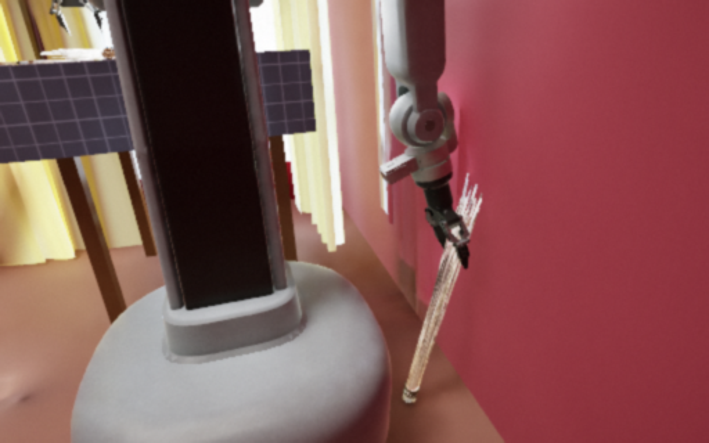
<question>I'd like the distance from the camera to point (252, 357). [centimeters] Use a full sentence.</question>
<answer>In camera coordinates, point (252, 357) has a depth of 71.1 cm.</answer>
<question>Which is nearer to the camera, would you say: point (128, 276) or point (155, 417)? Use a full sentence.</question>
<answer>Of point (128, 276) and point (155, 417), the one in front from the camera's view is point (155, 417).</answer>
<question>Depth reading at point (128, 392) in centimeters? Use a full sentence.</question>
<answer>Point (128, 392) is at a depth of 65.7 cm.</answer>
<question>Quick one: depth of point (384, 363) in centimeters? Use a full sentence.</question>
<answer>In this image, the depth of point (384, 363) is roughly 74.2 cm.</answer>
